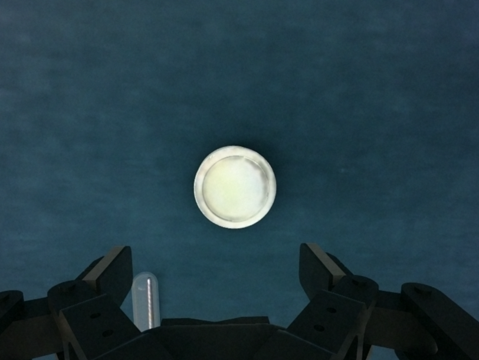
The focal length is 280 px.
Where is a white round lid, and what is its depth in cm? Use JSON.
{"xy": [242, 176], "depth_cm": 19.9}
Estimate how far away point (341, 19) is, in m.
0.212
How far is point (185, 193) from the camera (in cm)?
23.1
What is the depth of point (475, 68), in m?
0.223
